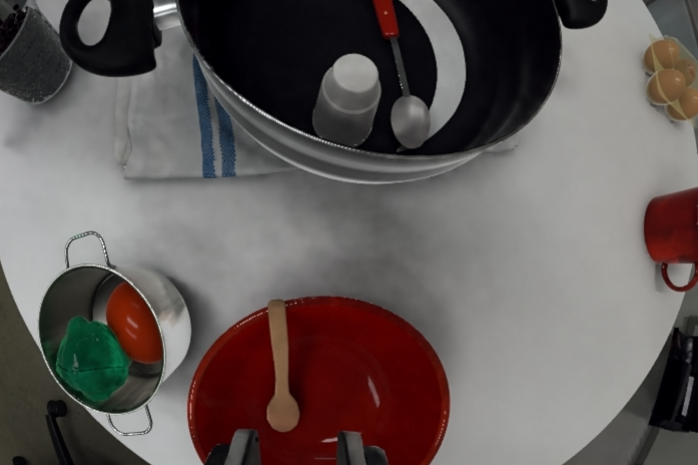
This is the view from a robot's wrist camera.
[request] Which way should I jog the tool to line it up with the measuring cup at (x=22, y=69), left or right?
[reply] Left
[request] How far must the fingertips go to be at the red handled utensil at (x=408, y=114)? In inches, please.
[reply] Around 9.1 inches
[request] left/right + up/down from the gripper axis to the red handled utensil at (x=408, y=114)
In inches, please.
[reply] 3.0 inches right / 5.4 inches up
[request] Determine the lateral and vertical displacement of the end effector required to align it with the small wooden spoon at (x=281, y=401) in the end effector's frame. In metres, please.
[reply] 0.016 metres left / 0.060 metres down
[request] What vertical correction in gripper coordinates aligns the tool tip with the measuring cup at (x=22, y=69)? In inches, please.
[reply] 7.0 inches up
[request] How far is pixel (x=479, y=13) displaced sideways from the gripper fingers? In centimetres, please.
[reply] 15.1 centimetres right
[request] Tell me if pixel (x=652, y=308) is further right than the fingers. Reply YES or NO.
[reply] YES
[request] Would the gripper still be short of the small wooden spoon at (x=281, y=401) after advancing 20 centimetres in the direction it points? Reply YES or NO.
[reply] NO
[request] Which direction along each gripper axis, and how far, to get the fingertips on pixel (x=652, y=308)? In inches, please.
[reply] 15.3 inches right / 1.9 inches down / 6.3 inches forward
